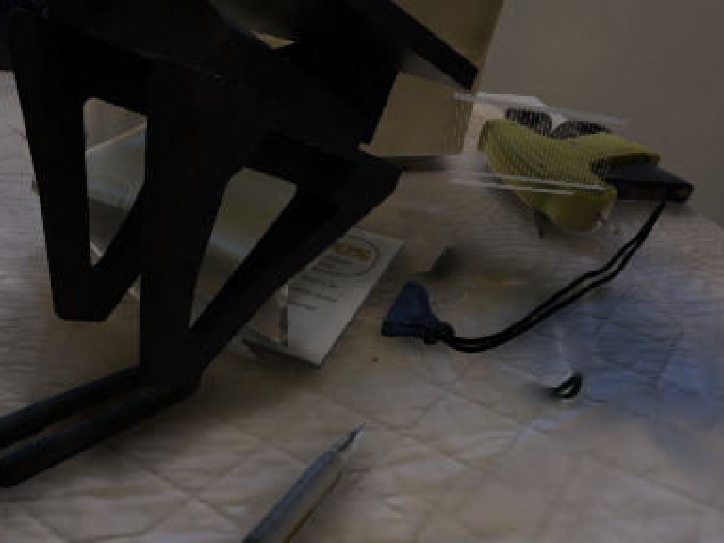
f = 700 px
How far back from the lens is the yellow-green tagging gun at (581,185) in cm?
=> 37.5 cm.
How far back from the lens is the translucent white pen at (281,526) in cm?
=> 18.4 cm.
How far back from the lens is the dark blue plastic cap at (413,296) in cm?
=> 29.7 cm.
How far back from the lens is point (215,42) in cm?
=> 13.3 cm.
How far back from the lens is point (451,65) in cm?
=> 16.4 cm.
